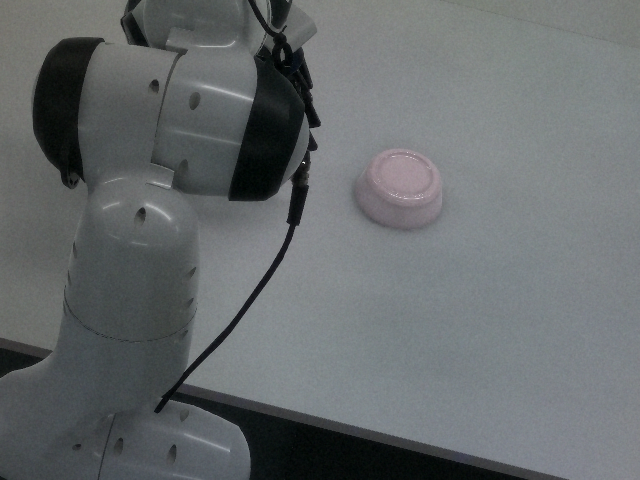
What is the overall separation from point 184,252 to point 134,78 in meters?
0.141

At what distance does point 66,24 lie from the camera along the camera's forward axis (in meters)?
1.825

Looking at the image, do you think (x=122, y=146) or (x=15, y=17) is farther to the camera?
(x=15, y=17)

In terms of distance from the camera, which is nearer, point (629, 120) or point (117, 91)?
point (117, 91)

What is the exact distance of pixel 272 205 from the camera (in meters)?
1.666

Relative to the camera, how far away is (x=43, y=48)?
1.788 meters

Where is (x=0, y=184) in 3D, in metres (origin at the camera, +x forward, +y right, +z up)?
(1.623, -0.415, 0.072)

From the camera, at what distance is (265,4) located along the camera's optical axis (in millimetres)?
1108

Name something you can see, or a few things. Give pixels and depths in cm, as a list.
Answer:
- pink bowl [389,183]: 165.7 cm

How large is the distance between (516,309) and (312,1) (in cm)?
61.9

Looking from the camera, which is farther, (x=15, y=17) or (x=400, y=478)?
(x=400, y=478)

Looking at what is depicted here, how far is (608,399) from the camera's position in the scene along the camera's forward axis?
60.90 inches

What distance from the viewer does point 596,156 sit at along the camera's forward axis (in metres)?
1.809

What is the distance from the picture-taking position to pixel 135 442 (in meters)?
1.107

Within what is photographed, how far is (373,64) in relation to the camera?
6.116 feet

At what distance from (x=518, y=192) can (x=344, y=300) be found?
1.069 ft

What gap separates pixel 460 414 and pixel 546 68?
0.650 m

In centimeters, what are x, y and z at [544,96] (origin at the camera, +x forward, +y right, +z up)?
(187.3, 33.6, 21.5)
